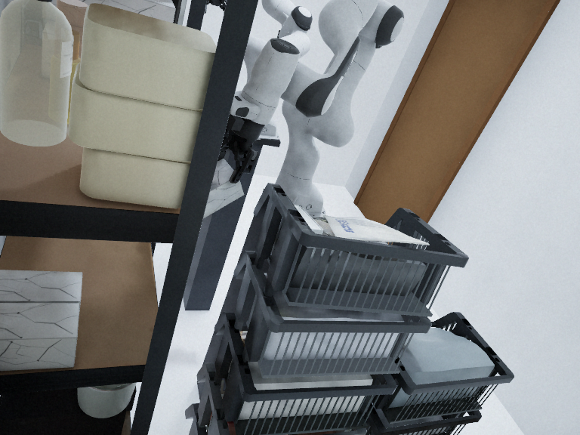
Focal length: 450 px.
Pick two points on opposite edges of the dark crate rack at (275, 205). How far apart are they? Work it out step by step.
Physical span ≈ 46.1 cm
Edges: (237, 300), (402, 357)
Apparent span = √((402 − 237)² + (357 − 300)²) = 175 px
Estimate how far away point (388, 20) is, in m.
1.216
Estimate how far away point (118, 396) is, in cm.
95.1
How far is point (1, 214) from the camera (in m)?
0.555
